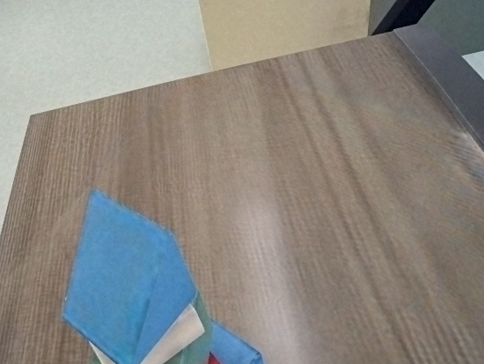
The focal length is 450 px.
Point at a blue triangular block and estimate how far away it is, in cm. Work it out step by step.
Location: (121, 273)
Edge pixels: (78, 245), (173, 322)
Apparent size = √((173 - 78)² + (322 - 245)²) = 122 px
Physical size ≈ 3.3 cm
Distance from the camera = focal length × physical size / apparent size = 450 × 3.3 / 122 = 12.2 cm
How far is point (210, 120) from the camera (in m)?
0.440
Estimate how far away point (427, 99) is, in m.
0.394
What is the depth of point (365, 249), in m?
0.312
